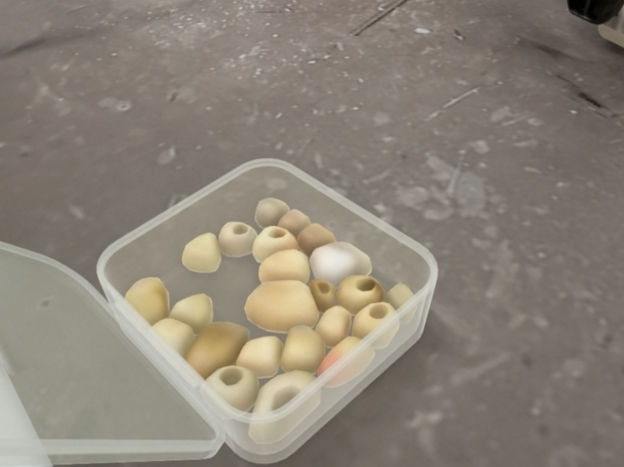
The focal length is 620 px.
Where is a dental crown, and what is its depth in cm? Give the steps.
Location: (288, 306)
Endpoints: (247, 299), (308, 287)
Apparent span = √((308 - 247)² + (299 - 287)²) = 62 px
Physical span ≈ 1.4 cm
Distance = focal length · physical span / apparent span = 620 · 1.4 / 62 = 14.0 cm
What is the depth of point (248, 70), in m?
0.23
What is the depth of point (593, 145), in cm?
18.0
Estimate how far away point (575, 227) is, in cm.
15.8
